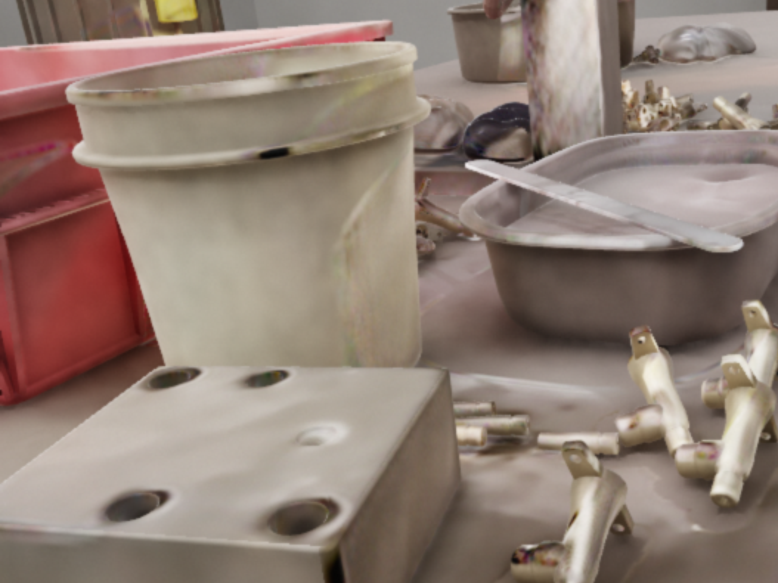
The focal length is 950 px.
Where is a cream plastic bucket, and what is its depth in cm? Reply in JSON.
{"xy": [223, 245], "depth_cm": 32.1}
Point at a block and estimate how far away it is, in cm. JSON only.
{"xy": [200, 480], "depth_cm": 23.4}
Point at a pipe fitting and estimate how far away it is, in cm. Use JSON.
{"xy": [576, 561], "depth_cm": 23.0}
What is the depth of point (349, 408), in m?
0.264
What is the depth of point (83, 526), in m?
0.219
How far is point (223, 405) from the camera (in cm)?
27.4
